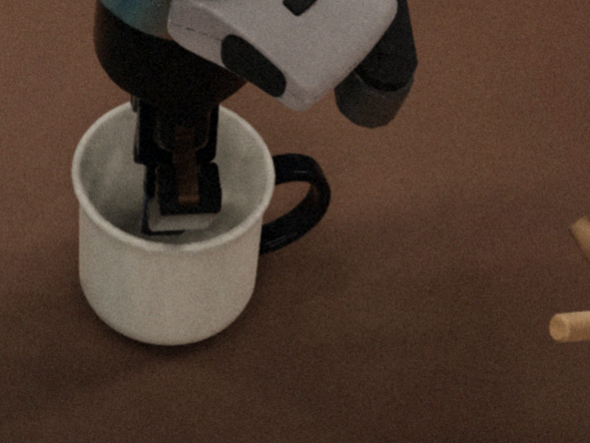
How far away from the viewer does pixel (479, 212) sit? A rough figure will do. 126 cm
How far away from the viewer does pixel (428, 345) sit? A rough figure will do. 121 cm
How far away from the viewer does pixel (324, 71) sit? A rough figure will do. 97 cm
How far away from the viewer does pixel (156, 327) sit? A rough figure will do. 117 cm
